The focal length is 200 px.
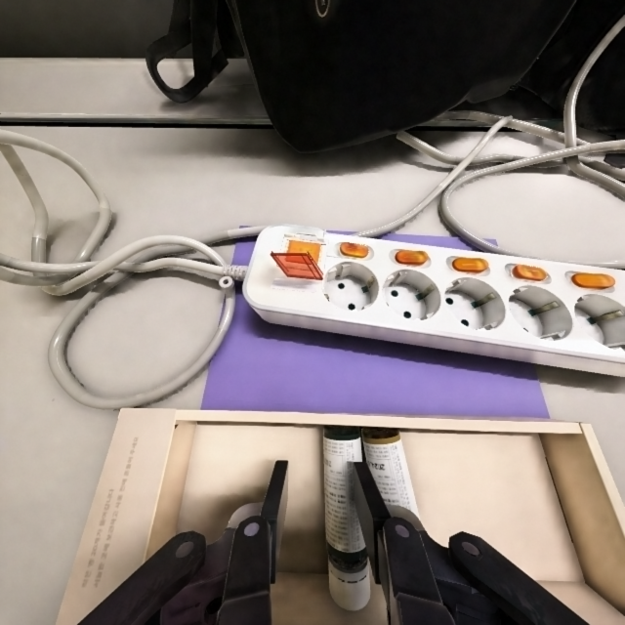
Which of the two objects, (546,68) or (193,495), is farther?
(546,68)

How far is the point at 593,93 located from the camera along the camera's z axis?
0.243m

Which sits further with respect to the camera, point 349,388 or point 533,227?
point 533,227

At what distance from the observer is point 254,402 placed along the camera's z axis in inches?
5.90

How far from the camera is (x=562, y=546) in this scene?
12.0 centimetres

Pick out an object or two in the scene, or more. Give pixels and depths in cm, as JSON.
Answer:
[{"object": "coiled light grey cable", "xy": [94, 272], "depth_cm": 15.6}, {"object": "white power strip", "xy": [435, 295], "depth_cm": 14.1}, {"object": "light grey power cable", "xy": [570, 156], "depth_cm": 22.4}]

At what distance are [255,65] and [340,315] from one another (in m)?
0.268

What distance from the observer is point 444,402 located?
0.150 meters

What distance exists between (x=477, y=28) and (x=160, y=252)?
1.069 ft

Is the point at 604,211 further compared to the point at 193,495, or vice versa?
the point at 604,211

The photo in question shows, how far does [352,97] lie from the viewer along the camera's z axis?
0.586 ft

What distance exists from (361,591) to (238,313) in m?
0.181

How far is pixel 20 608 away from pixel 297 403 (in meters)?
0.193

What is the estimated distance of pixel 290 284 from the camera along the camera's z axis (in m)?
0.138

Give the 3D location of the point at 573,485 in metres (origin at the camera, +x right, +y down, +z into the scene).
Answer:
(0.160, 0.106, 0.121)

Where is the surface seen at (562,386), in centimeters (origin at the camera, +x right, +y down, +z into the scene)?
(19.6, 5.8, 15.5)

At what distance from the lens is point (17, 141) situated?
0.138 m

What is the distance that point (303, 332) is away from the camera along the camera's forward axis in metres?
0.168
